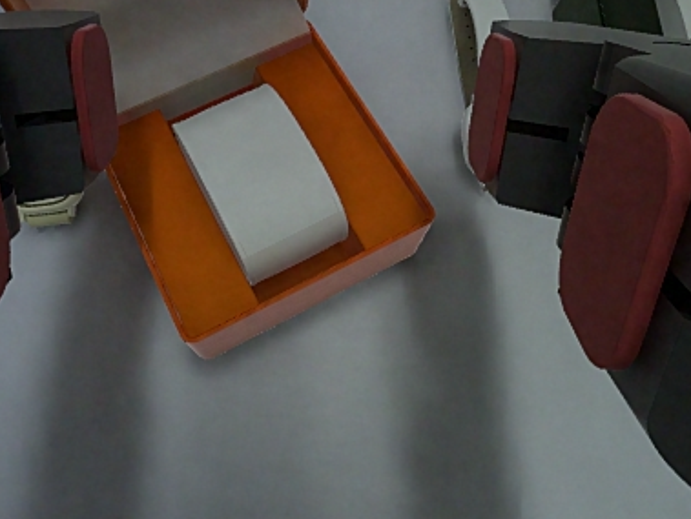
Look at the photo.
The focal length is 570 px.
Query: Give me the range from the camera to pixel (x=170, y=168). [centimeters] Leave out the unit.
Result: 21.1
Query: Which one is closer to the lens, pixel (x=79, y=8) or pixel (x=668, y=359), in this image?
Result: pixel (x=668, y=359)
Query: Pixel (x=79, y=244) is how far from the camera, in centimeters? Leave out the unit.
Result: 23.3
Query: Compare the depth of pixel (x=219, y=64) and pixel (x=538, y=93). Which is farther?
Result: pixel (x=219, y=64)
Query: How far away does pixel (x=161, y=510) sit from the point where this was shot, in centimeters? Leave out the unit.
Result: 20.6
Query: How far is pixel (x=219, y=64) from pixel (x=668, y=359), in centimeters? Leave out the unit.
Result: 19.7
